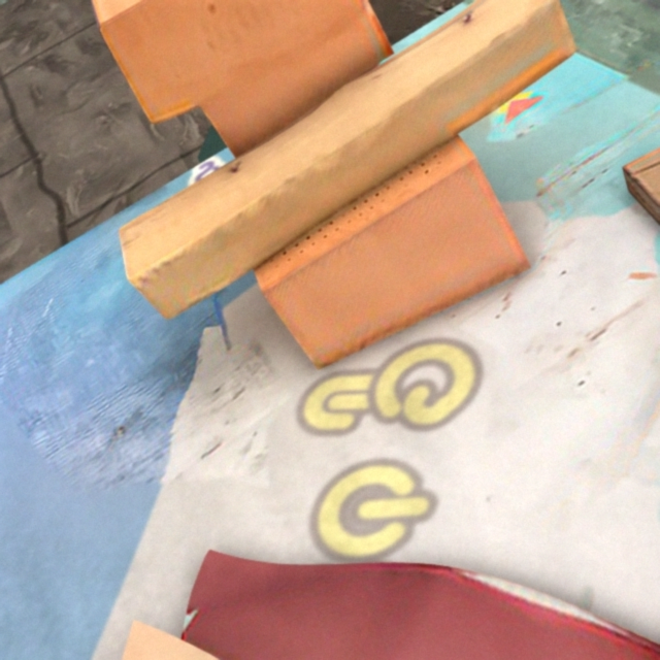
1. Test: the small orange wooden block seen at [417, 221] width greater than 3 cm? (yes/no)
Yes.
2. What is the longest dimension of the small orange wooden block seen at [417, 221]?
About 11 cm.
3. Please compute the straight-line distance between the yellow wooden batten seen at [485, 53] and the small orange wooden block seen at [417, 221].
About 7 cm.
